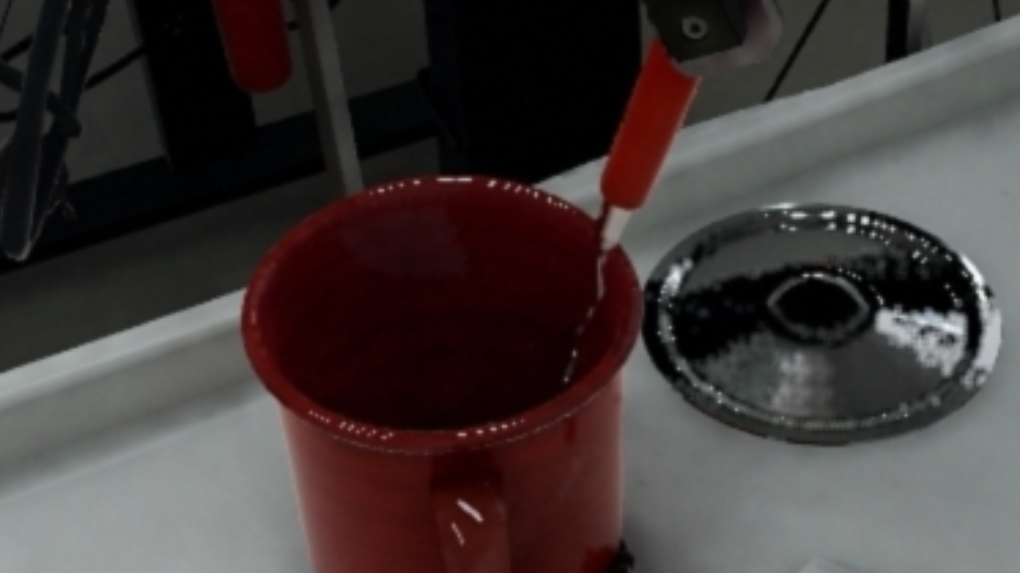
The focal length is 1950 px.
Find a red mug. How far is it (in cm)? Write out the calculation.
Pixel: (451, 250)
Endpoints: (277, 410), (622, 444)
Apparent size = √((622 - 277)² + (444 - 410)²) = 347 px
True size ≈ 8.0 cm
Depth = focal length × true size / apparent size = 1950 × 8.0 / 347 = 45.0 cm
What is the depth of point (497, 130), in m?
0.720
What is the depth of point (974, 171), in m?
0.589
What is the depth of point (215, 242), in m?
1.757
